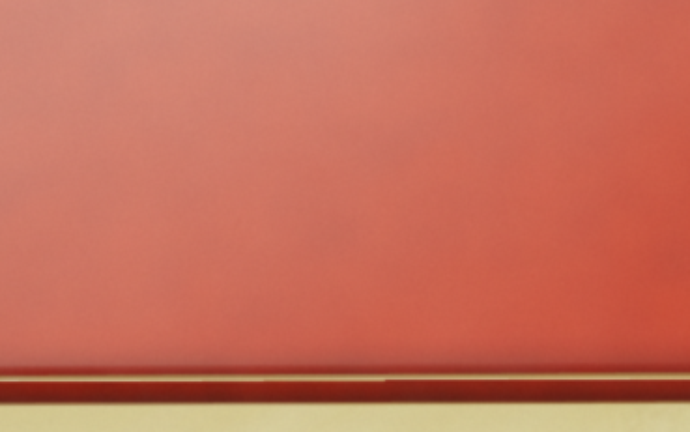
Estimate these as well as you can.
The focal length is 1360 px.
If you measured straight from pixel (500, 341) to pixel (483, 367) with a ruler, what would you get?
0.002 m
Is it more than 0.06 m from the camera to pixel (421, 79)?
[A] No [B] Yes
[B] Yes
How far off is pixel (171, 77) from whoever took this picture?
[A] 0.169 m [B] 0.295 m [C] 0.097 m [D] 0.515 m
[C] 0.097 m
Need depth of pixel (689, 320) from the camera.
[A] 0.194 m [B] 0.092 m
[B] 0.092 m
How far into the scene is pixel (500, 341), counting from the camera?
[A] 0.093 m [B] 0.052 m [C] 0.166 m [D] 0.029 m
[A] 0.093 m
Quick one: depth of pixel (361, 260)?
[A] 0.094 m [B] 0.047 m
[A] 0.094 m
